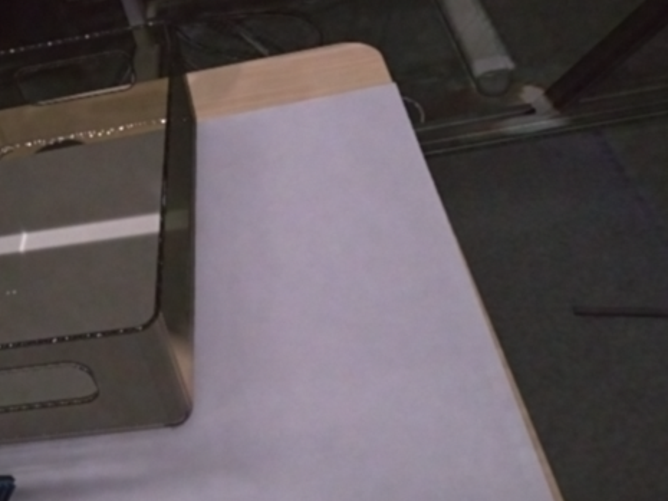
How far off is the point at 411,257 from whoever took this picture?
Approximately 42.3 cm.
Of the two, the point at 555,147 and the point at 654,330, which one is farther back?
The point at 555,147.
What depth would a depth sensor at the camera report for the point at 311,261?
Approximately 42.8 cm.
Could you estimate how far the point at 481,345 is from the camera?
Approximately 38.1 cm.
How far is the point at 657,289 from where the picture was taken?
Approximately 118.0 cm.
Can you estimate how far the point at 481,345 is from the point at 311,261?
Approximately 10.1 cm.
